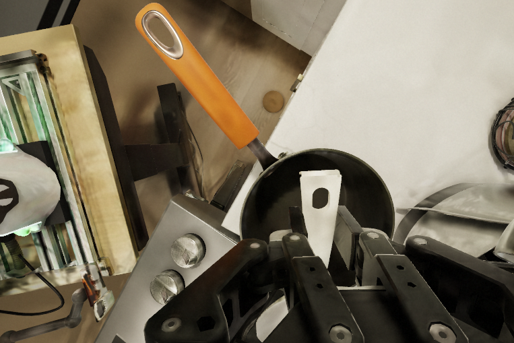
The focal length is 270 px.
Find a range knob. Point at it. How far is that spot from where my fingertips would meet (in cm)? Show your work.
Where the fingertips would meet: at (315, 221), depth ~ 16.9 cm
Range knob: at (192, 246), depth ~ 40.0 cm
Ahead = object depth - fingertip depth = 40.0 - 16.9 = 23.1 cm
Right of the fingertips ~ -14.3 cm
Down from the fingertips ~ 7.4 cm
Straight-line distance = sqrt(ahead**2 + right**2 + down**2) = sqrt(23.1**2 + (-14.3)**2 + 7.4**2) = 28.2 cm
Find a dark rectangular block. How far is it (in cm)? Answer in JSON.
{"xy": [236, 174], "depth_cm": 91.5}
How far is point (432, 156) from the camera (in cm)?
40.3
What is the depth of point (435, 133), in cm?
39.7
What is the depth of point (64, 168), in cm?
55.4
